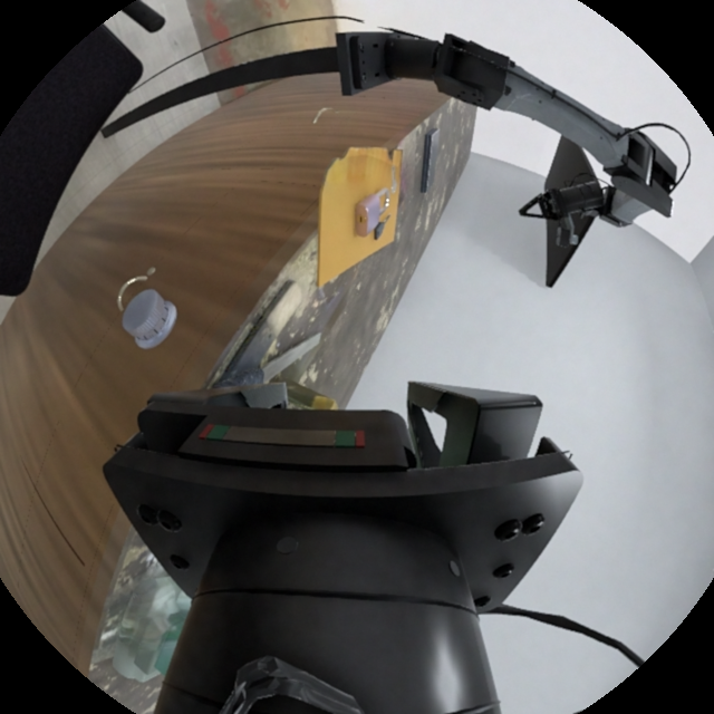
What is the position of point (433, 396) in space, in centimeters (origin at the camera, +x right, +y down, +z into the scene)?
(2.6, 1.3, 9.5)

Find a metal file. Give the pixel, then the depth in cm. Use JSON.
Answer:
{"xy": [272, 366], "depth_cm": 31.2}

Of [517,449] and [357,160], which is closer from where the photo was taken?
[517,449]

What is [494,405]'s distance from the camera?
0.217 feet

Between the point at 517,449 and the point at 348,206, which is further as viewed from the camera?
the point at 348,206

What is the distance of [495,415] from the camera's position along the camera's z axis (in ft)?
0.218

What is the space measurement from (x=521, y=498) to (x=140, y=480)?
2.84 inches

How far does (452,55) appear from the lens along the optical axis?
0.207 meters

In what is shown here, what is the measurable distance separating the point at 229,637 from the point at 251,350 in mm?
271

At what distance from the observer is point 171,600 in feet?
0.649

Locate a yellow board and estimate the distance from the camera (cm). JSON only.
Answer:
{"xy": [343, 200], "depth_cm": 32.9}

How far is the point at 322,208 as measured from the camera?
0.297 metres

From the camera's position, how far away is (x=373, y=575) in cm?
3.2

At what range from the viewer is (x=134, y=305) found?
0.245 m

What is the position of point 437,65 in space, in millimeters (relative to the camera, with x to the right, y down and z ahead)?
(93, -336, 202)

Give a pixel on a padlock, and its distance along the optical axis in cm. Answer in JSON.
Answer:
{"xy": [370, 211], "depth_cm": 36.8}

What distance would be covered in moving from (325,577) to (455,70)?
0.426m

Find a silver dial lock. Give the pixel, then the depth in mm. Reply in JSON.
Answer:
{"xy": [137, 314], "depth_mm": 238}

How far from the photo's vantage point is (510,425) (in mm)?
68

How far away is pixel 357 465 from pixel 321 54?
0.465m

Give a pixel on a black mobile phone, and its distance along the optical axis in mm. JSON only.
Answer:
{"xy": [427, 184], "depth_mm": 632}

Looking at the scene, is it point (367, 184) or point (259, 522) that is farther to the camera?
point (367, 184)
